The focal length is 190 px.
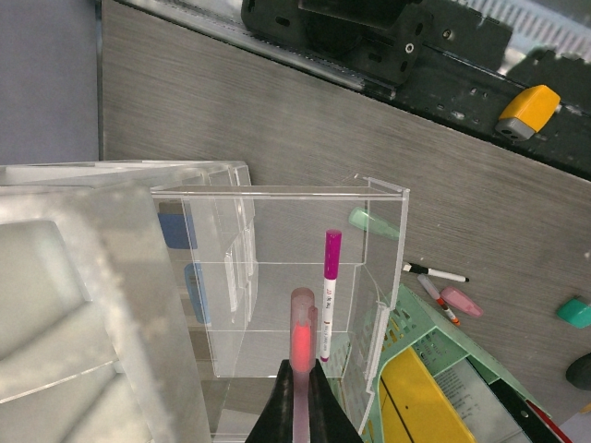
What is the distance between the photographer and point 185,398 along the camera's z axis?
0.378 ft

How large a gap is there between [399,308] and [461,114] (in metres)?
0.294

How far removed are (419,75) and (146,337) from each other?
35.4 centimetres

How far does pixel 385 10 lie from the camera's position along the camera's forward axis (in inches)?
4.74

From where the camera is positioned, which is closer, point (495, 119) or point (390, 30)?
point (390, 30)

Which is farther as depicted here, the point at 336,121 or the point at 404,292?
the point at 404,292

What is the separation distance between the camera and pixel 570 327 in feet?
1.240

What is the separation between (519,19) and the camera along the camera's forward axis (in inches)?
8.58

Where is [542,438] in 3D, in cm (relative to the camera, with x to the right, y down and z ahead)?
(34.1, 30.0, 26.4)

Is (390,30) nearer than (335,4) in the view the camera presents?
No

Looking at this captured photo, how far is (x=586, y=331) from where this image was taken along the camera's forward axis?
0.382 m

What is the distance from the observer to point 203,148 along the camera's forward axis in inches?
10.52

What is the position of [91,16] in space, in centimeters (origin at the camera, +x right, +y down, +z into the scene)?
(-27.5, -27.8, 25.9)

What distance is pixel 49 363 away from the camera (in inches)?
3.15

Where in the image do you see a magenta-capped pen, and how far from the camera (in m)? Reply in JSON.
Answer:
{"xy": [324, 342], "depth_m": 0.182}

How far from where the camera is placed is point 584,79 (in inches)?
9.26

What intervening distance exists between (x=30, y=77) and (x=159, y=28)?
0.513 ft

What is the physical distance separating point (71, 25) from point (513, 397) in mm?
822
